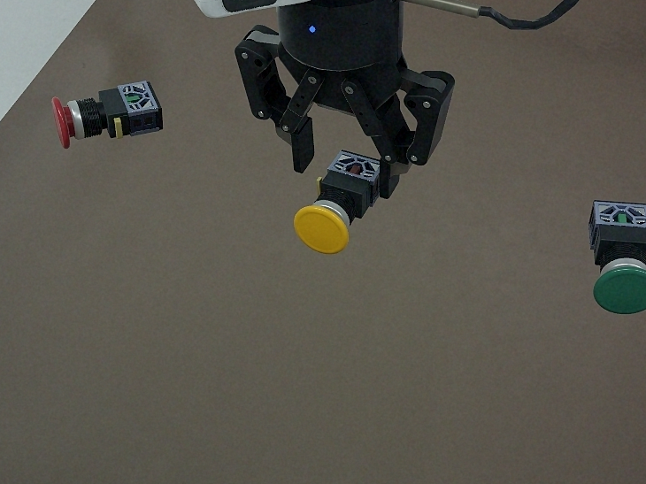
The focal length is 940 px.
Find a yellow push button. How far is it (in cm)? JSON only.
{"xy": [321, 221], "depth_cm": 62.0}
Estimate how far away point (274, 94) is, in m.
0.639
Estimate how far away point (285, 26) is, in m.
0.543
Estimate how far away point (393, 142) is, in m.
0.605
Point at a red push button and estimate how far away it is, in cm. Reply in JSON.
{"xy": [142, 111], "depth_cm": 71.1}
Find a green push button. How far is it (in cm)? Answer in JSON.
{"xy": [620, 253], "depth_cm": 58.8}
